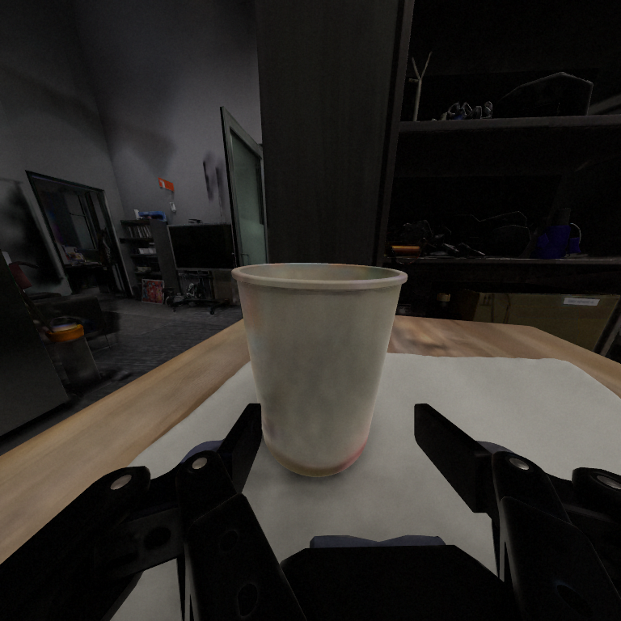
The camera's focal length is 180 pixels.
* **point column 605, row 384 depth:** 21 cm
* **point column 605, row 384 side relative to gripper (left/right):** right
* **point column 430, row 324 L/R of the fingertips:** right
